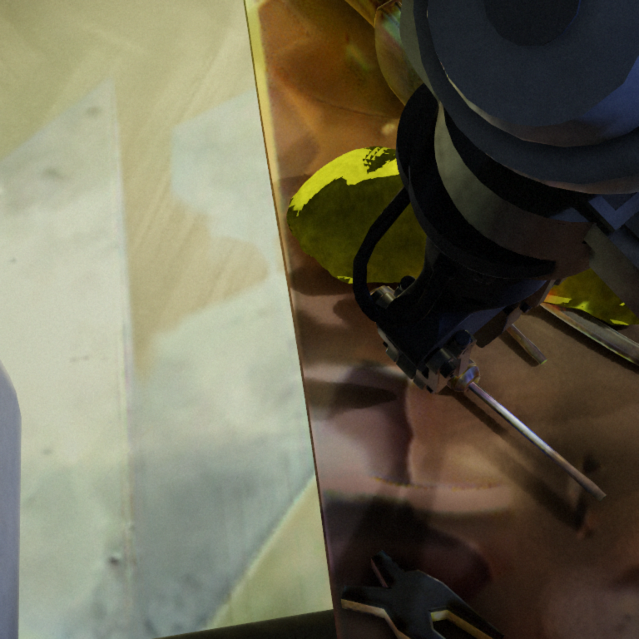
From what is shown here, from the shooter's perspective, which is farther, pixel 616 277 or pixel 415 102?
pixel 415 102

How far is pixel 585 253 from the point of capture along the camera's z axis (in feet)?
1.052

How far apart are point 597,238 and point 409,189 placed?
0.076m

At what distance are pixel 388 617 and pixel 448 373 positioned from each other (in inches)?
5.11

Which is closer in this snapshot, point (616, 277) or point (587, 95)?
point (587, 95)

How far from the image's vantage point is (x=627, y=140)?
0.793 feet

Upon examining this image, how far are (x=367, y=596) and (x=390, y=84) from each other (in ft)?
1.049

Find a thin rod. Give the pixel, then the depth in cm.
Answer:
[520, 336], 56.2 cm

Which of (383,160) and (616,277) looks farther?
(383,160)

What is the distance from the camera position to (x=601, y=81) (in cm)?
22.4

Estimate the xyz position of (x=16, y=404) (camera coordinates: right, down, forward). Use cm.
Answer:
(-7.7, 2.2, 27.9)

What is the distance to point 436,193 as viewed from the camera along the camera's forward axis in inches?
13.85

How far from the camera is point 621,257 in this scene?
29.8cm

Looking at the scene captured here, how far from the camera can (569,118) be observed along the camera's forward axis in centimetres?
23.1

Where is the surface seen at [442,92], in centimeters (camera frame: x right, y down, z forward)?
(3.0, -5.5, 26.7)

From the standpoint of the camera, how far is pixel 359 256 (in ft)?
1.225

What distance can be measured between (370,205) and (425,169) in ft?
0.694

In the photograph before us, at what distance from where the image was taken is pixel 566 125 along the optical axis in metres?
0.233

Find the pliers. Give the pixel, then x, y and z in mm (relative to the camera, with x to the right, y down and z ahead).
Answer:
(413, 612), at (41, 128, 478)
